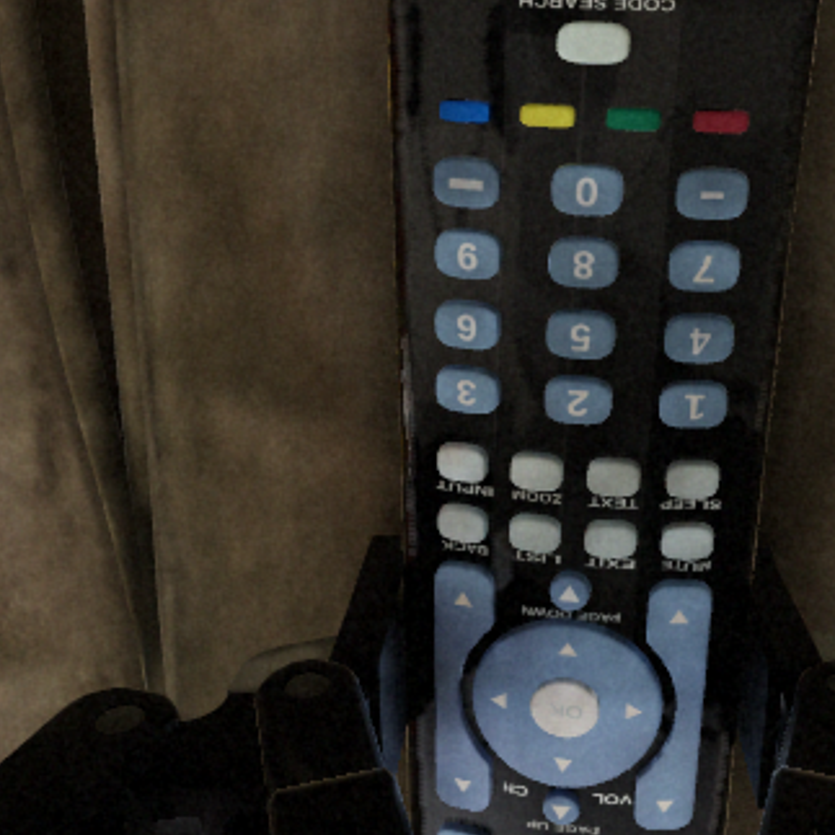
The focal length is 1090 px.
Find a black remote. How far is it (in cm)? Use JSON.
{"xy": [613, 47], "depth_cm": 11.8}
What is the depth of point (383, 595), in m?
0.146
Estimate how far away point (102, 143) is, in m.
0.159
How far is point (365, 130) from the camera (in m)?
0.147
